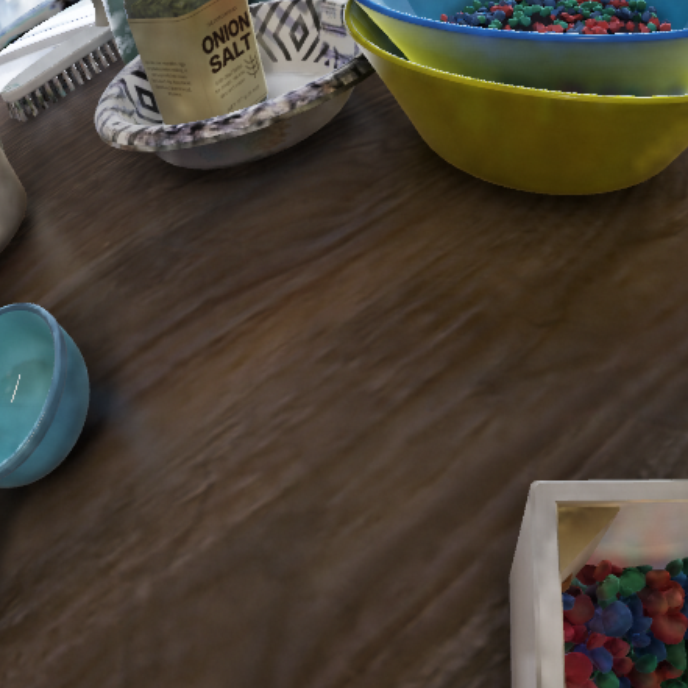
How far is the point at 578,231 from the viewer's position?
0.740 ft

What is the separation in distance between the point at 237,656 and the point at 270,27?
31.7cm

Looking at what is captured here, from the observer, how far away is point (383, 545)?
164 mm

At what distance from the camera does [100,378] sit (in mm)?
222

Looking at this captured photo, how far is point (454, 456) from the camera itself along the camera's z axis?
0.580ft

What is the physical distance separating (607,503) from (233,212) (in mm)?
210

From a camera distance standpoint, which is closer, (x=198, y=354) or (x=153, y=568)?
(x=153, y=568)

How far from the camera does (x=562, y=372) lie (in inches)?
7.40

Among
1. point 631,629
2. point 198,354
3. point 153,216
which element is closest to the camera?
point 631,629

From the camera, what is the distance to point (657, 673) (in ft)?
0.37

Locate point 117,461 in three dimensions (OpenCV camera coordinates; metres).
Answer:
(-0.078, 0.037, 0.198)

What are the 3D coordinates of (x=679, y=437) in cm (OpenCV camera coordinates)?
(10.2, 2.7, 16.6)

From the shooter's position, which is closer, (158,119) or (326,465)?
(326,465)

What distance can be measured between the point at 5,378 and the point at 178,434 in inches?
3.12

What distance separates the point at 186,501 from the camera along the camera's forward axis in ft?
0.60

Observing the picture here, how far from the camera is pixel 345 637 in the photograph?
0.15 m

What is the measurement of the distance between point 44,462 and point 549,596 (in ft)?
0.52
